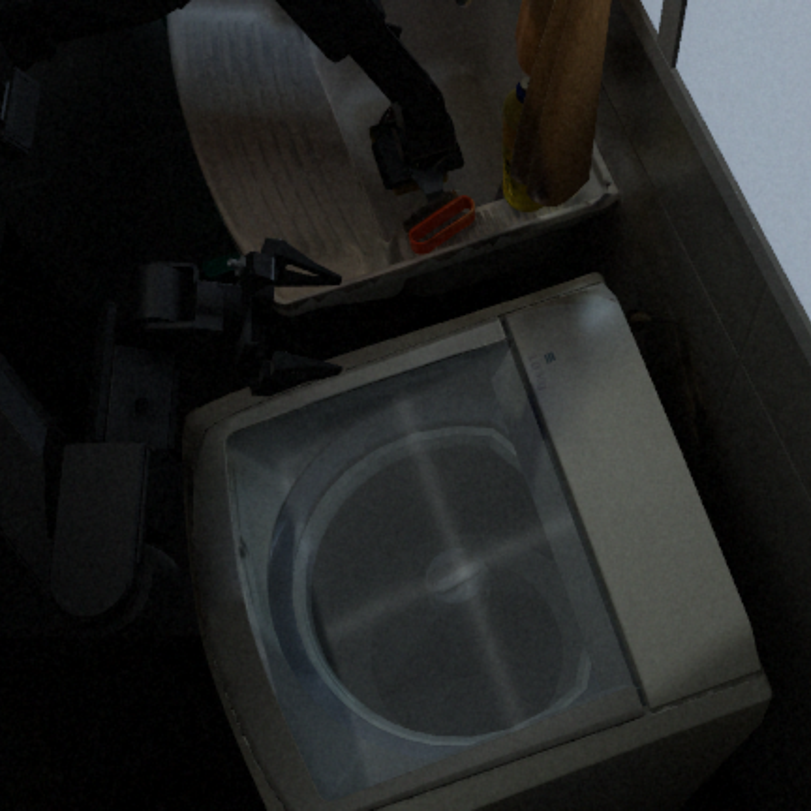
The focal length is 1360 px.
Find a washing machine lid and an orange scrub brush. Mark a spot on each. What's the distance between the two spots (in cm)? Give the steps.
Washing machine lid: pixel (351, 582), depth ≈ 153.8 cm
Orange scrub brush: pixel (445, 211), depth ≈ 175.5 cm
Difference across the image ≈ 46.0 cm
Depth difference = 175.5 - 153.8 = 21.7 cm
Distance = √(difference across the image² + depth difference²) = √(46.0² + 21.7²) = 50.9 cm
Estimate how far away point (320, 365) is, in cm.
133.9
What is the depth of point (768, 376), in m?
1.472
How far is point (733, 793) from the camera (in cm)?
233.0
